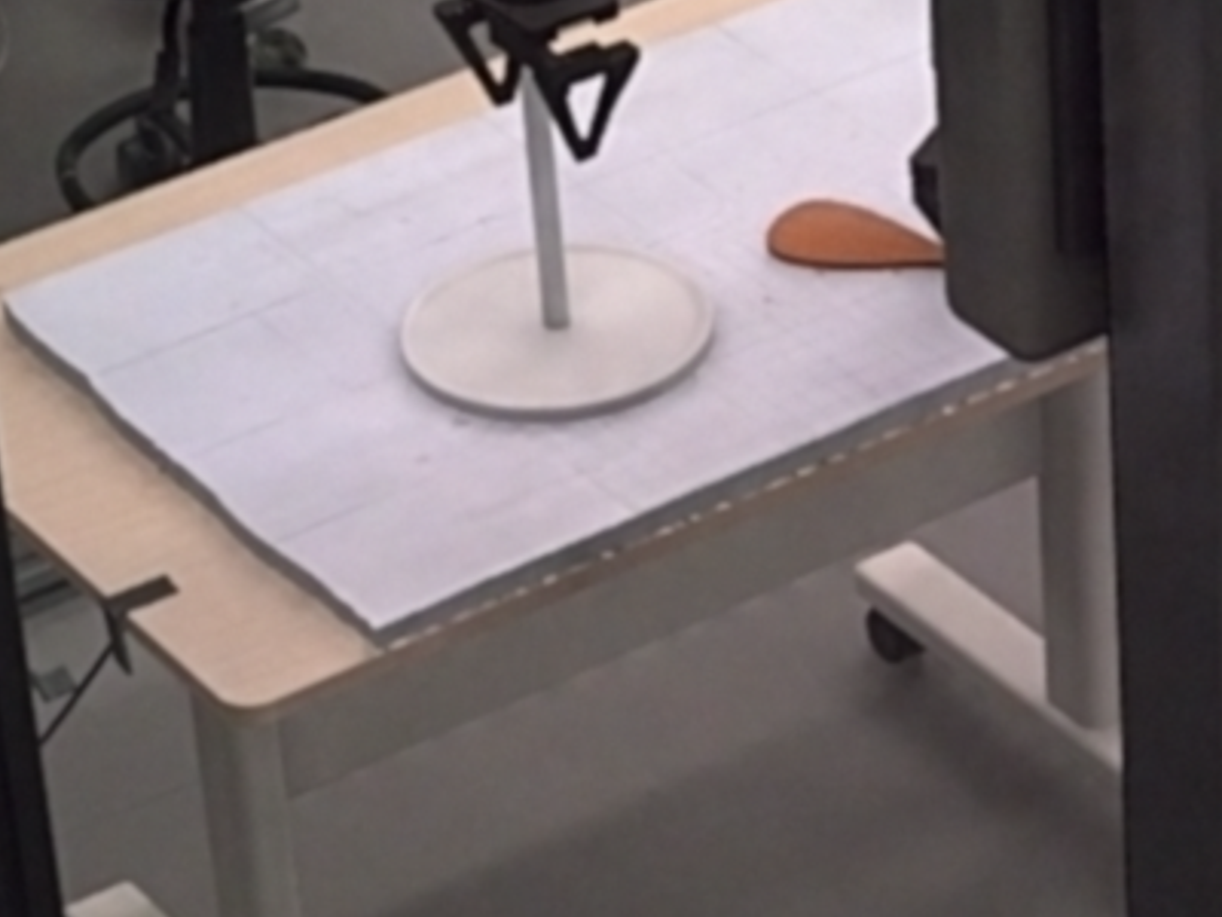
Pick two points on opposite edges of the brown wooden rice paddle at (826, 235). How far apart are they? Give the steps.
Actual size ~ 11.0 cm
Opposite edges: (766, 235), (928, 235)
Size in the image = 928 - 766 = 162 px
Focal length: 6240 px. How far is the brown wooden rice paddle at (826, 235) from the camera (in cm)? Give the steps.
Distance from the camera = focal length * actual size / size in the image = 6240 * 11.0 / 162 = 423.7 cm
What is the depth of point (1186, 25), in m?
3.40
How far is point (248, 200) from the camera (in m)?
4.37
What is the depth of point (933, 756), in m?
4.83
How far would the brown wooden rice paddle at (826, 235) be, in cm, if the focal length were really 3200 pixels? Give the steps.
Distance from the camera = focal length * actual size / size in the image = 3200 * 11.0 / 162 = 217.3 cm
